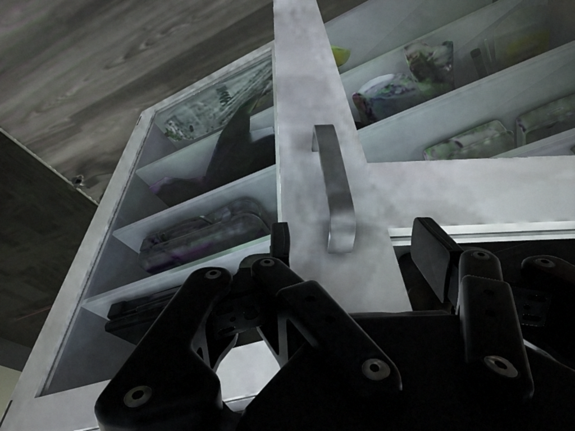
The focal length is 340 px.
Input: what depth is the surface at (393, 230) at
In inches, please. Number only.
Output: 8
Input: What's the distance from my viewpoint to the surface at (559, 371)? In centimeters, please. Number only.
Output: 8
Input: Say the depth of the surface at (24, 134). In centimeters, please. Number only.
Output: 149
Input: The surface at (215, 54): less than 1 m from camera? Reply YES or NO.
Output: NO
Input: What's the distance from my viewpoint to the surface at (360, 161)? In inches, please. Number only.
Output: 10
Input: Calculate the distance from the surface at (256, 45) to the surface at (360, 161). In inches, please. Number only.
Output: 47
